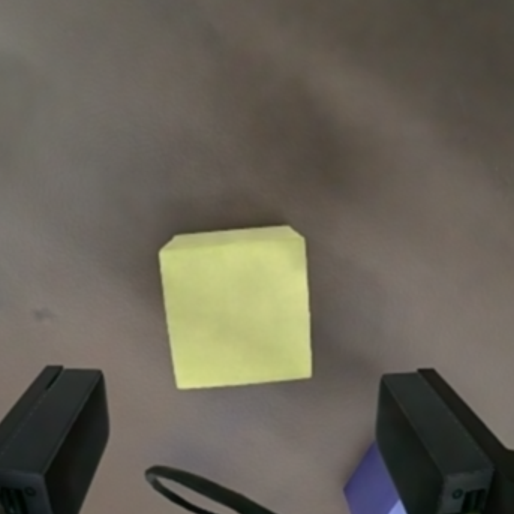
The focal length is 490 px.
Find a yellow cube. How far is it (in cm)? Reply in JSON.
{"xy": [230, 304], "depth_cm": 20.2}
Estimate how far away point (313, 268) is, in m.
0.258
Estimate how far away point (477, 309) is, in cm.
26.4
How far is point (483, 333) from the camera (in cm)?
26.8
